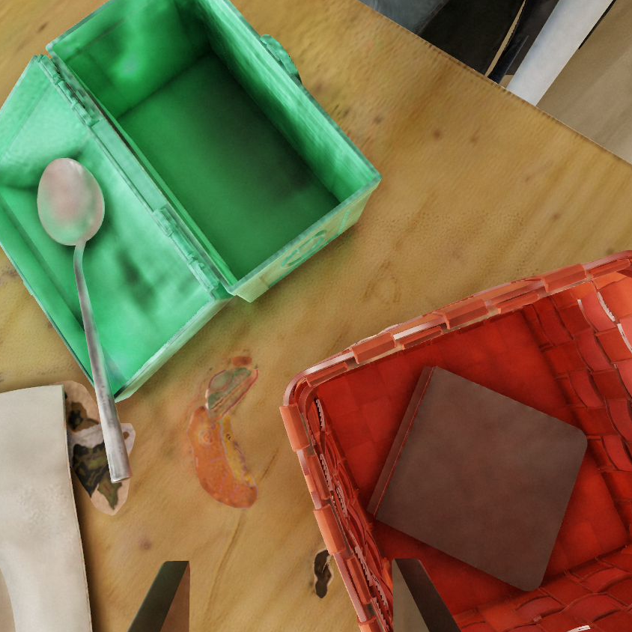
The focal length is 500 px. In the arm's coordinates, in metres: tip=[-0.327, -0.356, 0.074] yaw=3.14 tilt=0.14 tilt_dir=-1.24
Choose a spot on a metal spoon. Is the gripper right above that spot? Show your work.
Metal spoon: pixel (66, 192)
Where the gripper would land: (298, 500)
Offset right in the image ≈ -0.119 m
Offset up in the image ≈ 0.152 m
Image right, in the arm's axes = (cos(yaw), sin(yaw)) = (cos(3.14), sin(3.14)) = (-1.000, 0.002)
Image up, in the arm's axes = (-sin(yaw), cos(yaw)) = (-0.002, -1.000)
Move = offset right * image right + offset up * image up = -0.119 * (-1.000, 0.002) + 0.152 * (-0.002, -1.000) = (0.119, -0.152) m
Goal = tip + move = (-0.327, -0.356) + (0.119, -0.152) = (-0.208, -0.508) m
Distance to move = sqrt(0.119^2 + (-0.152)^2) = 0.193 m
Lined up (within 0.02 m)? 0.193 >= 0.02, so no
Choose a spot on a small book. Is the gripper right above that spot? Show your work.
Small book: pixel (504, 463)
Where the gripper would land: (298, 500)
Offset right in the image ≈ 0.088 m
Offset up in the image ≈ 0.018 m
Image right, in the arm's axes = (cos(yaw), sin(yaw)) = (cos(3.14), sin(3.14)) = (-1.000, 0.002)
Image up, in the arm's axes = (-sin(yaw), cos(yaw)) = (-0.002, -1.000)
Move = offset right * image right + offset up * image up = 0.088 * (-1.000, 0.002) + 0.018 * (-0.002, -1.000) = (-0.088, -0.018) m
Goal = tip + move = (-0.327, -0.356) + (-0.088, -0.018) = (-0.415, -0.374) m
Distance to move = sqrt((-0.088)^2 + (-0.018)^2) = 0.090 m
Lined up (within 0.02 m)? 0.090 >= 0.02, so no
